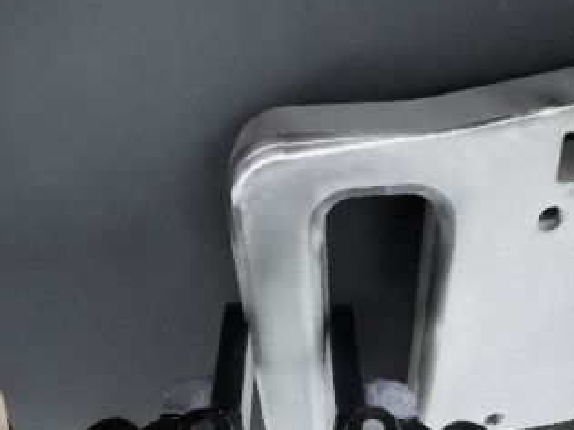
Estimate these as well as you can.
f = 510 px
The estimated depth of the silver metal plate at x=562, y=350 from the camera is 13.5 centimetres.
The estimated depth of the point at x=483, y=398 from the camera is 14.6 centimetres.
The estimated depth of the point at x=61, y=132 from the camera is 14.4 centimetres.
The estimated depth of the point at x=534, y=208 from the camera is 10.8 centimetres.
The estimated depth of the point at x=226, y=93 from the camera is 13.3 centimetres.
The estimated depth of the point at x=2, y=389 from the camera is 23.1 centimetres.
